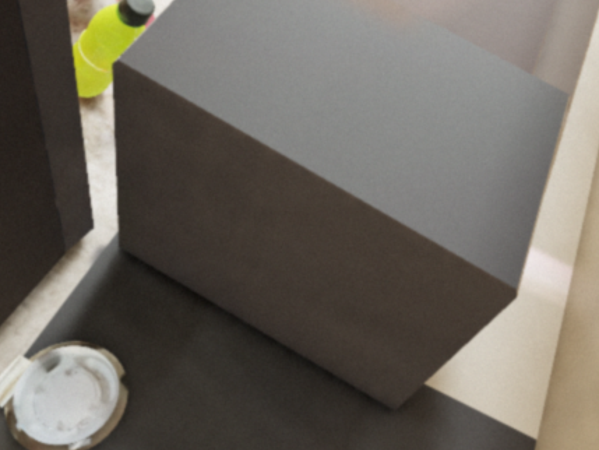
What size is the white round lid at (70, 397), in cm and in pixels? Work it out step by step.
Real size ≈ 8.5 cm
Edges: (22, 373), (108, 416)
Size in pixels = √((108 − 22)² + (416 − 373)²) = 96 px
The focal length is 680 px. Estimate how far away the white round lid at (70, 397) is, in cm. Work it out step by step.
Distance from the camera = focal length × real size ÷ size in pixels = 680 × 8.5 ÷ 96 = 60.2 cm
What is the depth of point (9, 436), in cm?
58.8
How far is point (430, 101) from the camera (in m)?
0.54
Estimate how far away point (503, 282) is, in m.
0.46
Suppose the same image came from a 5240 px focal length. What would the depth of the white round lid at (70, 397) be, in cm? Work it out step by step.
Distance from the camera = focal length × real size ÷ size in pixels = 5240 × 8.5 ÷ 96 = 464.0 cm
